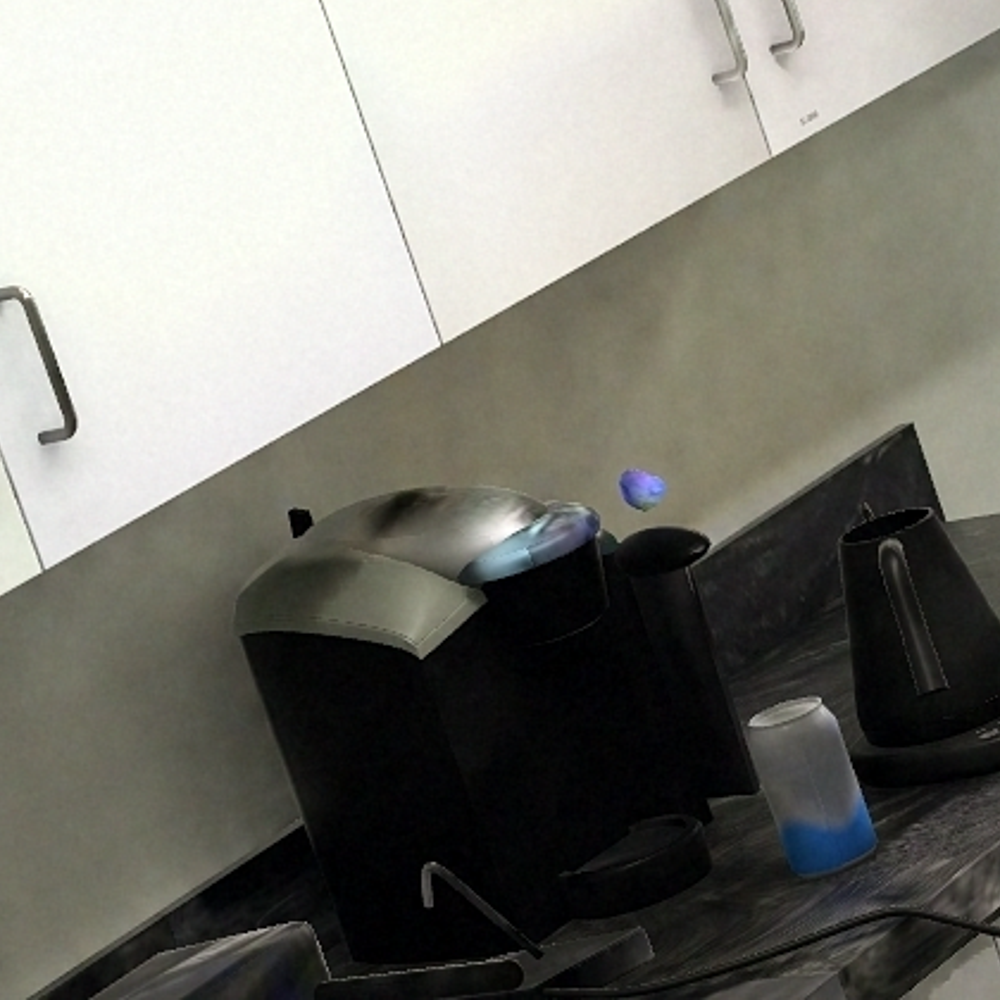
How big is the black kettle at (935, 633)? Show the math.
Physical size ≈ 18.3 cm
Edges: (921, 507), (948, 737)
Size in the image = √((948 - 921)² + (737 - 507)²) = 232 px
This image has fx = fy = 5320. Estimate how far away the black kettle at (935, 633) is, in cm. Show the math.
Distance from the camera = focal length × physical size / size in the image = 5320 × 18.3 / 232 = 419.6 cm
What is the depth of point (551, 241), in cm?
401.9
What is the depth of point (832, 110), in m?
4.311
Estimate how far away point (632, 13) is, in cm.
413.7
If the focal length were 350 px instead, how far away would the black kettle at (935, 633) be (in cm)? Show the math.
Distance from the camera = focal length × physical size / size in the image = 350 × 18.3 / 232 = 27.6 cm
